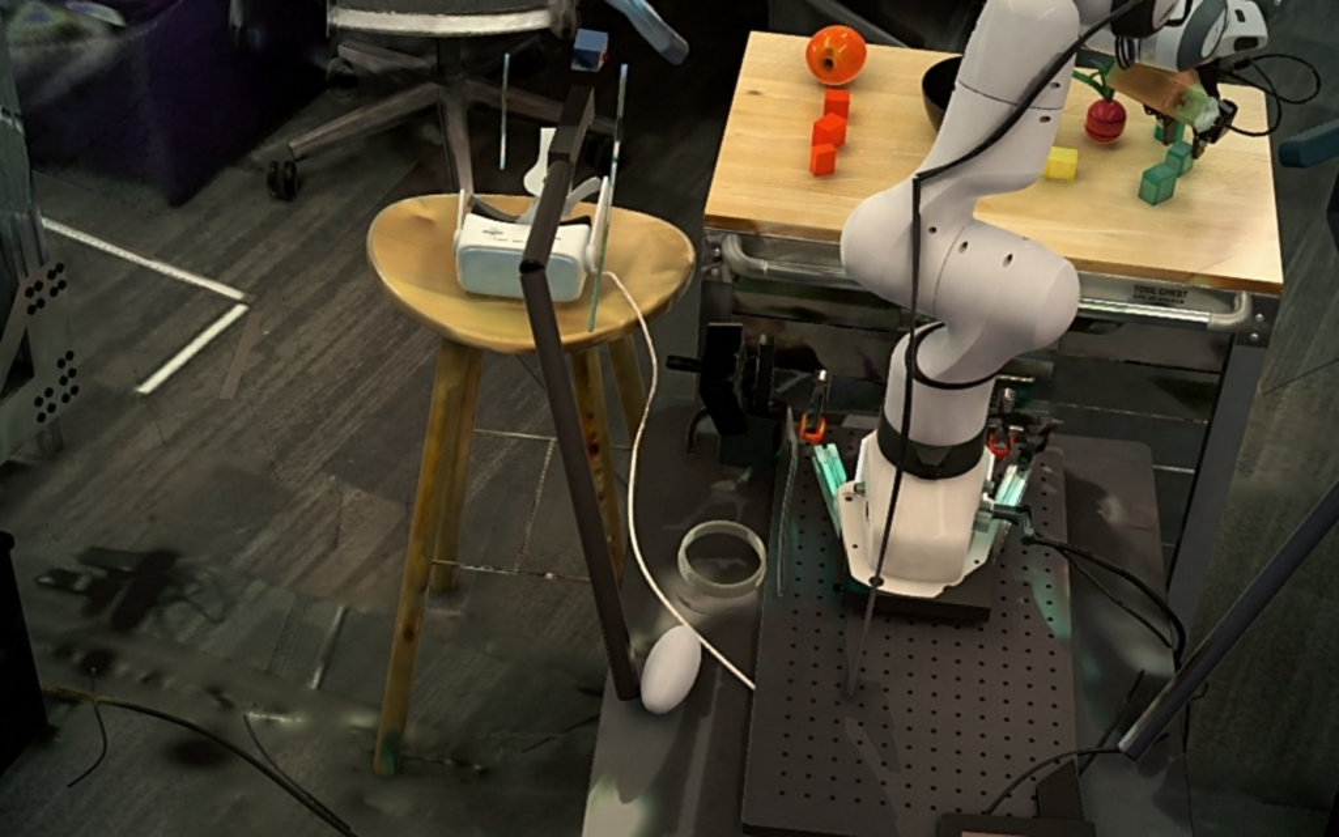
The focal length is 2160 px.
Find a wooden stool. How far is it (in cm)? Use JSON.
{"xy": [457, 314], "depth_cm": 269.5}
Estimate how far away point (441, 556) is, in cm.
338.5
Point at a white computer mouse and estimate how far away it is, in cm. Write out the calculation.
Pixel: (667, 662)
Opposite edges: (648, 657), (694, 680)
Size in the image = sqrt((694 - 648)^2 + (680 - 657)^2) = 51 px
Real size: about 5.3 cm
Depth = focal length * real size / size in the image = 2160 * 5.3 / 51 = 224.5 cm
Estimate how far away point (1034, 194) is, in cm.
273.8
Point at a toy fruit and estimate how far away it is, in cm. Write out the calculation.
Pixel: (838, 52)
Opposite edges: (805, 55), (866, 55)
Size in the image = 866 - 805 = 61 px
Real size: about 8.2 cm
Depth = focal length * real size / size in the image = 2160 * 8.2 / 61 = 290.4 cm
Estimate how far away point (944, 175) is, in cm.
214.8
